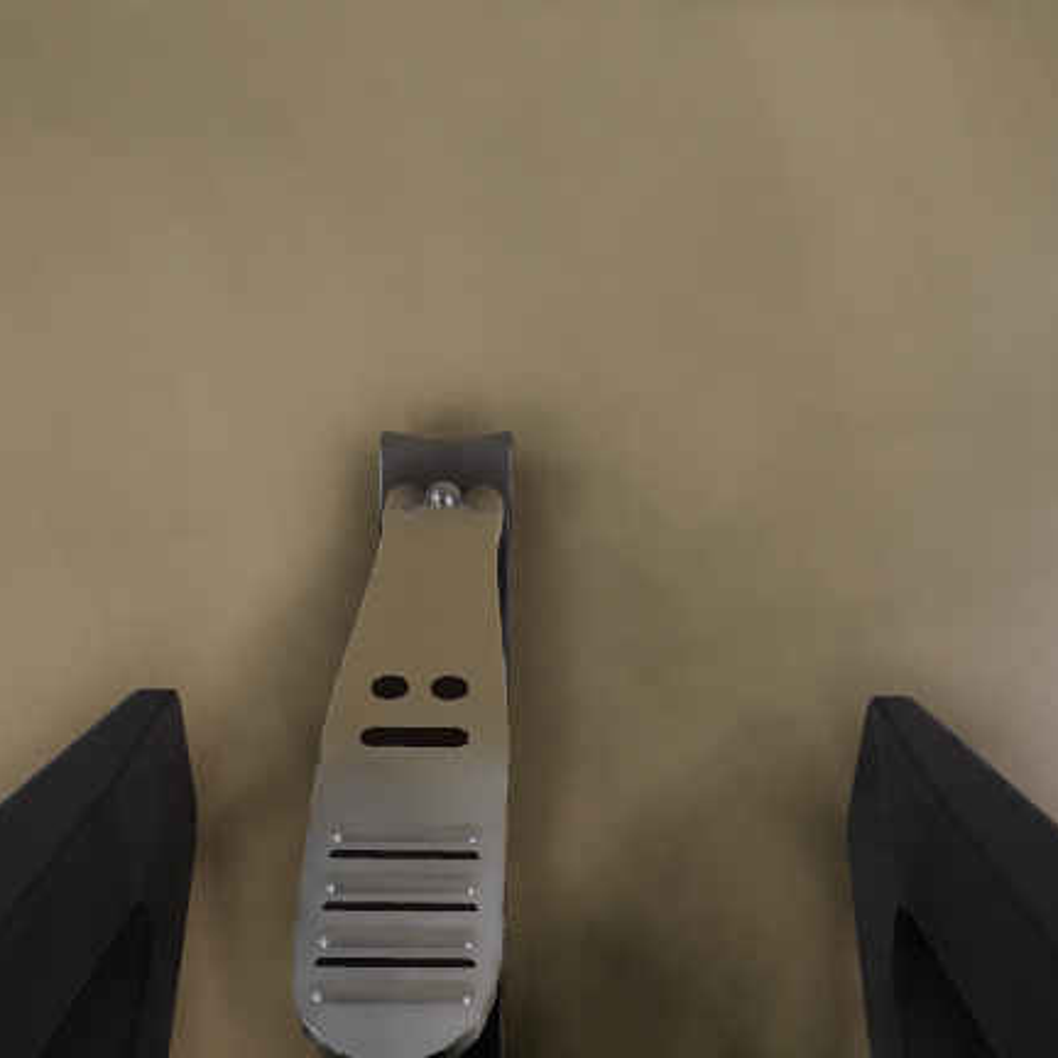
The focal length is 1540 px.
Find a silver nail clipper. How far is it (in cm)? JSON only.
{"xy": [437, 900], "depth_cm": 7.5}
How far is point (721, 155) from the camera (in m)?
0.129
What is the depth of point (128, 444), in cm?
12.4
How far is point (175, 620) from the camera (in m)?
0.122
